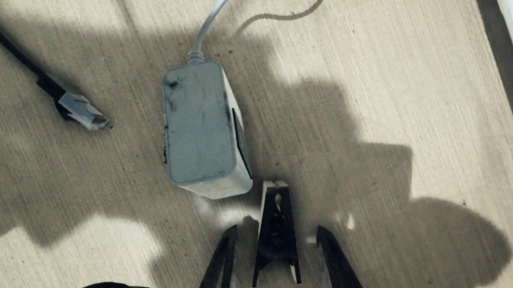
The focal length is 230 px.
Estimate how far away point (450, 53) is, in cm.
13.9
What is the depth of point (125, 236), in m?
0.146
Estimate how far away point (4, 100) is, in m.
0.142
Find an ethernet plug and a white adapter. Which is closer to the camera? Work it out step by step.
Ethernet plug: at (62, 103), depth ~ 13.0 cm
White adapter: at (194, 126), depth ~ 9.2 cm
Compare the depths: 9.2 < 13.0
Closer: white adapter
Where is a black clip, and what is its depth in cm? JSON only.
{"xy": [272, 250], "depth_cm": 12.6}
